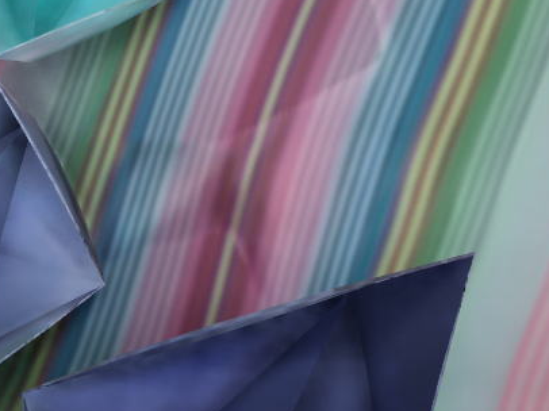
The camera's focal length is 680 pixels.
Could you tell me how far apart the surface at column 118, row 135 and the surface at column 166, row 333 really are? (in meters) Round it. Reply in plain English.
The segment joining the surface at column 118, row 135 and the surface at column 166, row 333 has a length of 0.04 m.
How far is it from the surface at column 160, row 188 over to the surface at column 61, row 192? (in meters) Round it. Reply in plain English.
The direct distance between the surface at column 160, row 188 and the surface at column 61, row 192 works out to 0.02 m.
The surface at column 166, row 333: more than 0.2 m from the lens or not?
No
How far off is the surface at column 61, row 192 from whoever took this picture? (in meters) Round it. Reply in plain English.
Along the camera's viewing axis, the surface at column 61, row 192 is 0.13 m out.
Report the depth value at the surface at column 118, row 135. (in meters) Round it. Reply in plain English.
Judging by eye, the surface at column 118, row 135 is 0.14 m from the camera.
